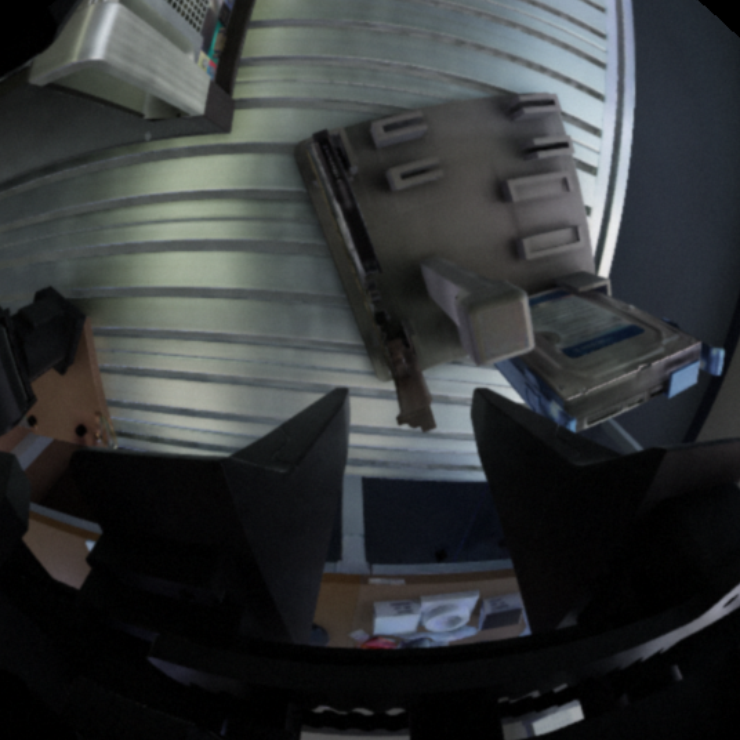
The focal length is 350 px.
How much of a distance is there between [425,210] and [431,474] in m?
0.259

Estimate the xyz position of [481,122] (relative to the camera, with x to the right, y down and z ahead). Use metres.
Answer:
(0.084, -0.194, 0.217)

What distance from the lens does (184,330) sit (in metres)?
0.284

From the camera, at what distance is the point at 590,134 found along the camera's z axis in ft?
0.727

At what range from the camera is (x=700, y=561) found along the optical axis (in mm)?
25

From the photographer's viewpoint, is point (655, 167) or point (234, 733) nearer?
point (234, 733)

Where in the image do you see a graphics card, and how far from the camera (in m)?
(412,374), 0.221 m

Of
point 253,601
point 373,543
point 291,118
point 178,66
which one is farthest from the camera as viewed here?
point 373,543

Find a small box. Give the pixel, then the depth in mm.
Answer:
(494, 615), 588 mm

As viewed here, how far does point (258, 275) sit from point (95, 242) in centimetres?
17.1

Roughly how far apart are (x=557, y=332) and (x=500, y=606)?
67.0cm

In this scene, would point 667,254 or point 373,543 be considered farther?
point 373,543

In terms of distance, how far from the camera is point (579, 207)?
9.60 inches

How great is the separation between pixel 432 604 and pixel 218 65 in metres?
0.835

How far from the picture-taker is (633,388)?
5.70 inches

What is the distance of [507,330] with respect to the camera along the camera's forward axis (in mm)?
140

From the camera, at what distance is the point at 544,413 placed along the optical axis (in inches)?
6.18

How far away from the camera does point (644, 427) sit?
139.4cm

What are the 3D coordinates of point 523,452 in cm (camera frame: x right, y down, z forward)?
(3.4, 1.8, 7.1)
